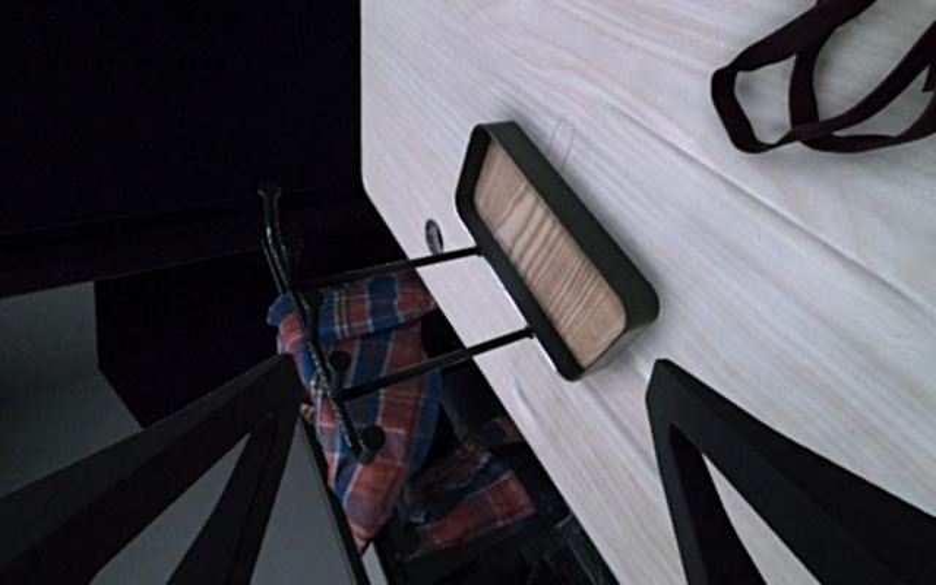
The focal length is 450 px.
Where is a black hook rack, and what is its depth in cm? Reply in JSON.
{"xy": [549, 255], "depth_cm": 35.1}
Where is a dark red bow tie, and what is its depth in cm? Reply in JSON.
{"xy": [808, 44], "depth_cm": 16.7}
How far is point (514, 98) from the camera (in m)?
0.352
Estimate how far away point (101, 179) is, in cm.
124.3
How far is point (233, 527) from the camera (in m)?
0.092
